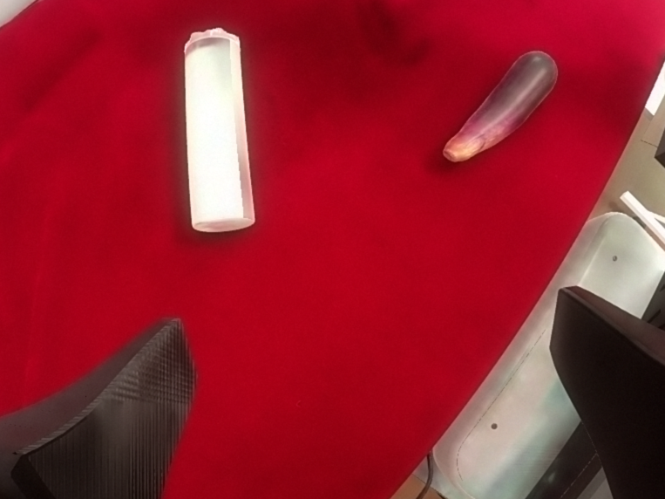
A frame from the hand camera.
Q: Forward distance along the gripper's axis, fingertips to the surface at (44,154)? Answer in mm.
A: 265
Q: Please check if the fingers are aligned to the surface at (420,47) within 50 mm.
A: Nope.
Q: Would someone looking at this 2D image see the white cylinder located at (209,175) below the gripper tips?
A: Nope.
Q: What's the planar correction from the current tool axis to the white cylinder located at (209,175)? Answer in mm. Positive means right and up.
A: -107, -22
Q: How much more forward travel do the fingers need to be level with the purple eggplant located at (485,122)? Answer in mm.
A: 289
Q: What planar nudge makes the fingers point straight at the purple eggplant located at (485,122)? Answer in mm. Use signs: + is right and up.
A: 112, 6
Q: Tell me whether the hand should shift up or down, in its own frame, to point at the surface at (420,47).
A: up
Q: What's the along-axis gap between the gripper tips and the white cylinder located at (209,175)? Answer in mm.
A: 224
